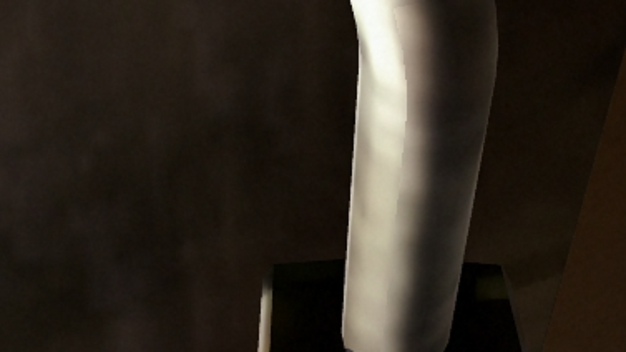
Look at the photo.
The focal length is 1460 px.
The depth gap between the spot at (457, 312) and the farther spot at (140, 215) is 26 millimeters.
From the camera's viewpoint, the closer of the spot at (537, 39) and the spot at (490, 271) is the spot at (490, 271).
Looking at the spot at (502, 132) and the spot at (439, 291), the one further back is the spot at (502, 132).
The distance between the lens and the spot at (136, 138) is 127 millimeters.
